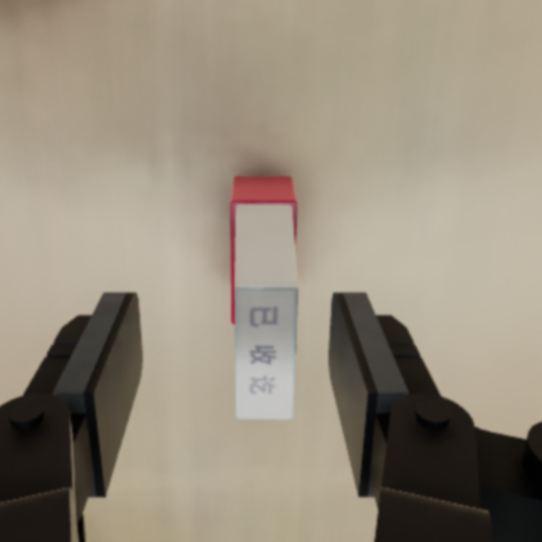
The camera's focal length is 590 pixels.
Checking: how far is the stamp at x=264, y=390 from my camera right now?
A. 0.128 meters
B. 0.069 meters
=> A
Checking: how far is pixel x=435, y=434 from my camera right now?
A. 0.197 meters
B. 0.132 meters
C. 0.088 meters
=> C
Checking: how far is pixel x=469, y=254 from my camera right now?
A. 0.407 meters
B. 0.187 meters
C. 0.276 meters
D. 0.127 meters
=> B
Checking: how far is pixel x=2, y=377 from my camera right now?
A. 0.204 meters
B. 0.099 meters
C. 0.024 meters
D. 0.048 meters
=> A
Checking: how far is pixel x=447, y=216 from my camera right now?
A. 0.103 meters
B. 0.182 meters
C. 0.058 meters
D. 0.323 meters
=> B
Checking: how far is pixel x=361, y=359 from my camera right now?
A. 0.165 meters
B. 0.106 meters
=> B
